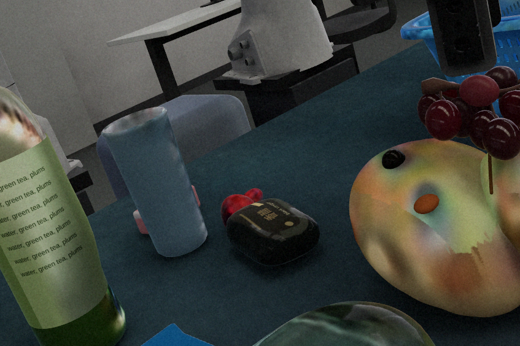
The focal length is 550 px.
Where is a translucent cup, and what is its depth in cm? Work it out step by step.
Pixel: (174, 235)
Edges: (130, 114), (194, 249)
Apparent span = sqrt((194 - 130)**2 + (249 - 114)**2) = 149 px
Actual span ~ 12.5 cm
Depth = focal length * actual span / apparent span = 550 * 12.5 / 149 = 46.1 cm
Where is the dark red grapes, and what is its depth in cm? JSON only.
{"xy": [517, 100], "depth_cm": 27.1}
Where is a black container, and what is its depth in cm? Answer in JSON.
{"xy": [271, 230], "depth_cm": 38.7}
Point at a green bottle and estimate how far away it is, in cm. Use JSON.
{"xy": [12, 189], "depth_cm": 31.6}
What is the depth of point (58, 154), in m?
0.739
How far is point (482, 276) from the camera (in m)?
0.262
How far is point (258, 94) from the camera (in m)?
0.962
